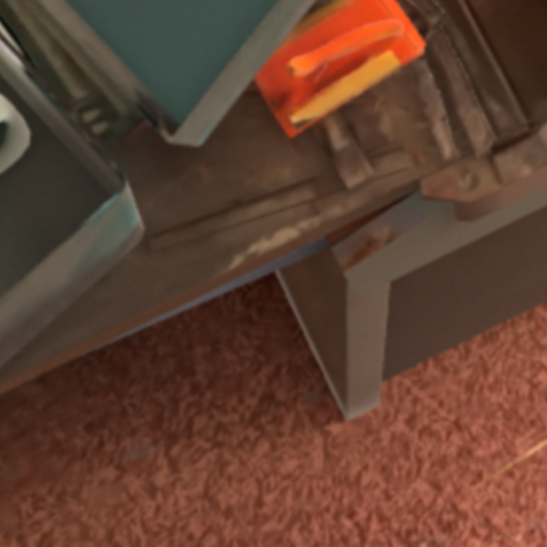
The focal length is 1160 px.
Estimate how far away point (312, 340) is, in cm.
180.4
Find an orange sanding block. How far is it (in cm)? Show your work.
Location: (385, 43)
Opposite edges: (265, 98), (402, 12)
Apparent size = √((402 - 265)² + (98 - 12)²) = 162 px
Physical size ≈ 14.8 cm
Depth = focal length · physical size / apparent size = 1160 · 14.8 / 162 = 106.0 cm
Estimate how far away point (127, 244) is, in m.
1.040
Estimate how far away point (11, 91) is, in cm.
108.9
